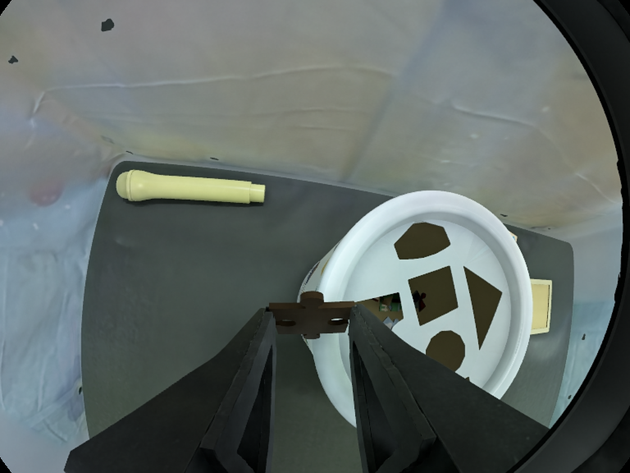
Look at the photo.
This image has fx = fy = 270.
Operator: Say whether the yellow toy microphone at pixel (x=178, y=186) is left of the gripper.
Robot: yes
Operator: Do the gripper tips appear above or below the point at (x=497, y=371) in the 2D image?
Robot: The gripper tips appear above the point at (x=497, y=371) in the 2D image.
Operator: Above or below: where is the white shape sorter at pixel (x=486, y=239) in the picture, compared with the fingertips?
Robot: The white shape sorter at pixel (x=486, y=239) appears above the fingertips in the picture.
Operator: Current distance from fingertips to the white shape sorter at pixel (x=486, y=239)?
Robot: The white shape sorter at pixel (x=486, y=239) is 15.7 centimeters away.
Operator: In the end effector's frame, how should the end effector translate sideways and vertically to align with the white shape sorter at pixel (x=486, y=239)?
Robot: The sideways and vertical offset from the gripper's axis to the white shape sorter at pixel (x=486, y=239) is 13.6 centimeters to the right and 1.1 centimeters down.
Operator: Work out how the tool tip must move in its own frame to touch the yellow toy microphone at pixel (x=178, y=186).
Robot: The TCP reaches the yellow toy microphone at pixel (x=178, y=186) after a tool-frame translation of 18.3 centimeters to the left, 2.2 centimeters down and 26.6 centimeters forward.
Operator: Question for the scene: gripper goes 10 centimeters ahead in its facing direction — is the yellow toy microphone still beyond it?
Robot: yes
